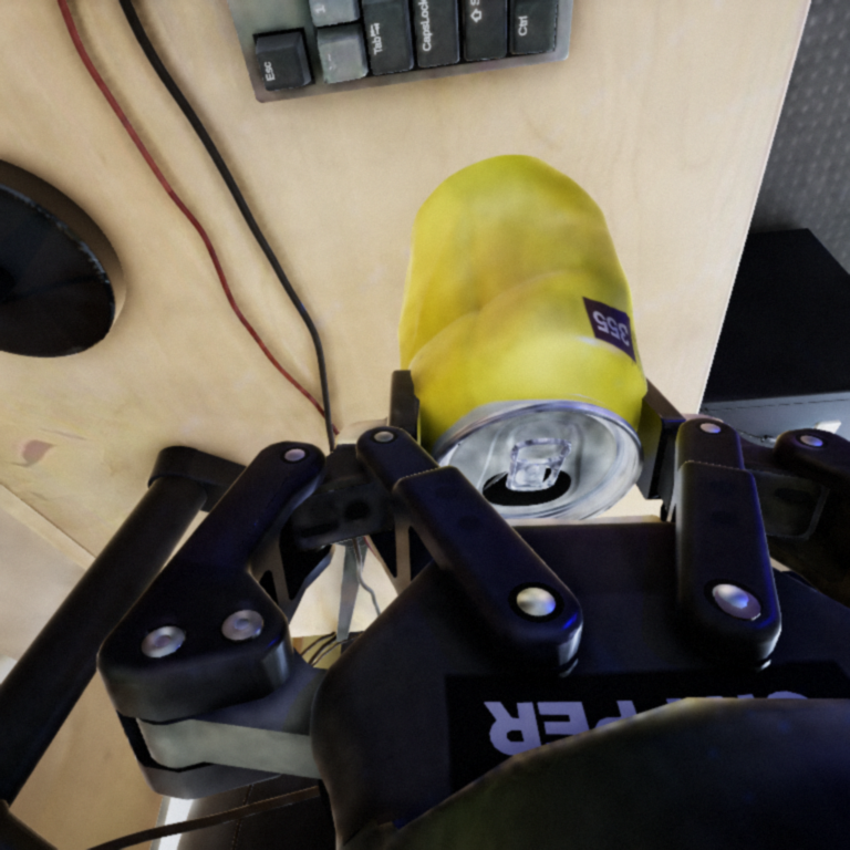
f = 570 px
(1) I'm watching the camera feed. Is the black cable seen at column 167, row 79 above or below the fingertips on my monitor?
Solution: above
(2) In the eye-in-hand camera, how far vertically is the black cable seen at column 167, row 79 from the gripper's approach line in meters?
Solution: up: 0.089 m
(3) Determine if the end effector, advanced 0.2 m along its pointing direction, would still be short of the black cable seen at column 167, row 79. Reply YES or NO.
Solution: NO
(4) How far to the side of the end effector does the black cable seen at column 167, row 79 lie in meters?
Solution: left: 0.137 m
